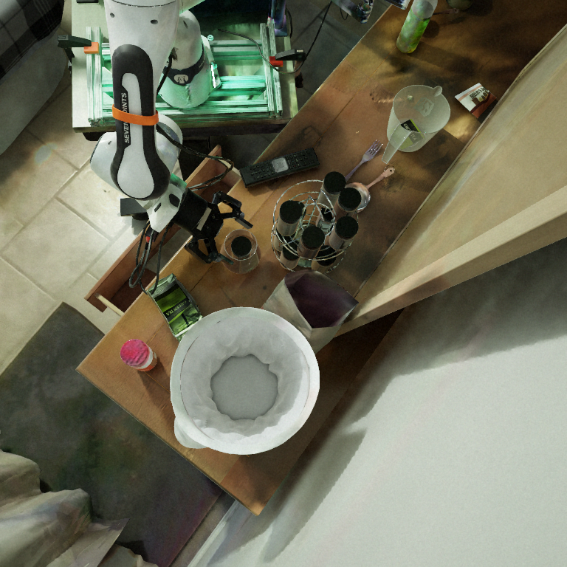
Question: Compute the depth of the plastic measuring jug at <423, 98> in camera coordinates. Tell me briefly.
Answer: Close to 1.28 m.

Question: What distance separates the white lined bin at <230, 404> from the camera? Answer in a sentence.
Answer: The camera is 1.14 m from the white lined bin at <230, 404>.

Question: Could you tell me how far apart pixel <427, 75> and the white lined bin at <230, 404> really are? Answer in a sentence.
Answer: That's roughly 0.99 m.

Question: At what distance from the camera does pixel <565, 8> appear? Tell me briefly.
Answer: 1.49 m from the camera.

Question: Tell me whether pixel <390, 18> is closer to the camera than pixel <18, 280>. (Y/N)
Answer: Y

